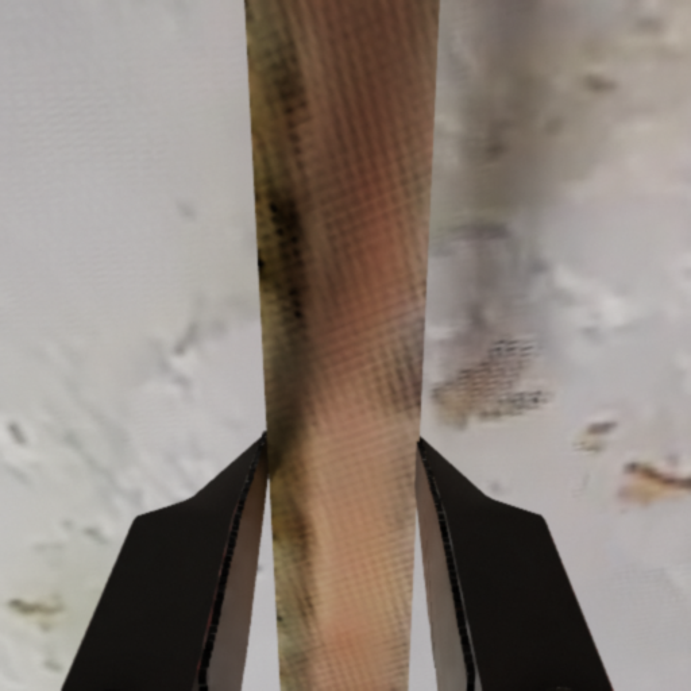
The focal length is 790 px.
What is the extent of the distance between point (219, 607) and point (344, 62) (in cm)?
6.2

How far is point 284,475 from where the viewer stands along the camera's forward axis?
11.9 cm

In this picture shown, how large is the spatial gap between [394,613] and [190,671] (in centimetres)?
7.0

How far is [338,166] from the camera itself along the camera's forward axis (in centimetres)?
9.8

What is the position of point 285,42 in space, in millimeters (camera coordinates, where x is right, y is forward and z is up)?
(-7, 91, 35)

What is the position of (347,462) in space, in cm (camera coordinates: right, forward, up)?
(0.0, 11.7, -1.7)

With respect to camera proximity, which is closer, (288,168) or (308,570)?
(288,168)

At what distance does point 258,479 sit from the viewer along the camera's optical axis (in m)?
0.107

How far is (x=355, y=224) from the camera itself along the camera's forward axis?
0.332 feet

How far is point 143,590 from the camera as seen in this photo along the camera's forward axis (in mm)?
76

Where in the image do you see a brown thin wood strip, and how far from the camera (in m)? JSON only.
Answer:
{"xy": [336, 612], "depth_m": 0.131}

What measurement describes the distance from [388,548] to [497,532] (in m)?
0.043

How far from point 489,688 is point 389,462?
5.4 cm

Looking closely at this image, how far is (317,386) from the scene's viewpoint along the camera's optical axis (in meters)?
0.112

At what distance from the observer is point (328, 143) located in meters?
0.097

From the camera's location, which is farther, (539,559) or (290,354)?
(290,354)

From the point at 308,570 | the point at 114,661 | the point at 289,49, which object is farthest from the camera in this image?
the point at 308,570

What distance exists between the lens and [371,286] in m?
0.105
